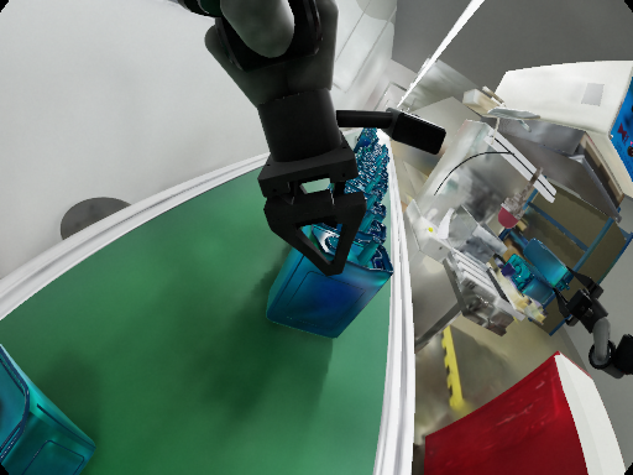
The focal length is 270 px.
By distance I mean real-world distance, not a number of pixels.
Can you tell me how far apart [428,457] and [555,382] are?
2.260 ft

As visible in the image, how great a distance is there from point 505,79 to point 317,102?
88.9 centimetres

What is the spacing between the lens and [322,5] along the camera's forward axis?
0.113 m

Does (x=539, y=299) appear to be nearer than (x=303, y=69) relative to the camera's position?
No

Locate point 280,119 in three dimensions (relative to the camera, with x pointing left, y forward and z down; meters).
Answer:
(0.024, 0.166, -0.079)

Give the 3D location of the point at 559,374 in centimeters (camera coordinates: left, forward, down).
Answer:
(-85.2, 57.2, 47.9)

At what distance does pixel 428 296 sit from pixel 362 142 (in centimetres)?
89.9

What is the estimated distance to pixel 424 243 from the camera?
0.682 metres

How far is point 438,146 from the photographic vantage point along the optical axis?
0.181 meters

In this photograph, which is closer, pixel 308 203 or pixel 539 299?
pixel 308 203

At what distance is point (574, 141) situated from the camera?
30.4 centimetres

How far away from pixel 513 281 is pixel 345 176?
54.4 cm

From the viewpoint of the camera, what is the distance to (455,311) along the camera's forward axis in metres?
0.622

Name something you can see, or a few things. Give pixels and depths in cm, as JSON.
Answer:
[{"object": "teal plastic container", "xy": [547, 261], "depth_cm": 41.4}]

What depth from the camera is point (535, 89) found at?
44.9 cm

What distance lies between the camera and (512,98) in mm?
555

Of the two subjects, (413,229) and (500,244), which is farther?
(413,229)

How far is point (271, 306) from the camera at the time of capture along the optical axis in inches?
10.52
